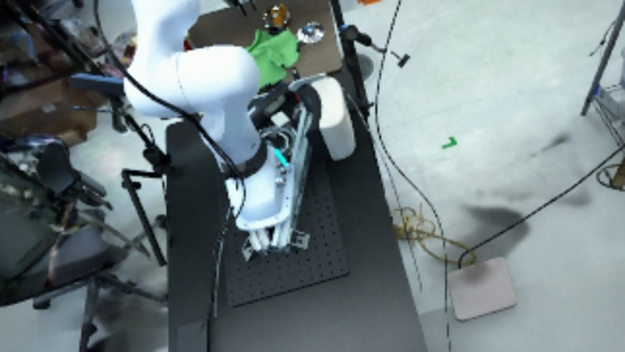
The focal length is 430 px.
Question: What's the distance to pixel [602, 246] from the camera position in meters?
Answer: 1.54

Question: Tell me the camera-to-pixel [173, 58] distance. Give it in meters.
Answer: 0.86

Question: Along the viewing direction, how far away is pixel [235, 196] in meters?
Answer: 1.06

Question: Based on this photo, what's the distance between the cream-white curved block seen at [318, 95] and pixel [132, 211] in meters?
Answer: 1.55

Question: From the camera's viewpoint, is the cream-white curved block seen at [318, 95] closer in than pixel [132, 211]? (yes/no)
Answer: yes

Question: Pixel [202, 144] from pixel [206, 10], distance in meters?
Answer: 1.97

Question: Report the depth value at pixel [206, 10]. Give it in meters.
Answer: 3.07

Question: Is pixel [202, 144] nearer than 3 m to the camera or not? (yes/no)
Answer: yes

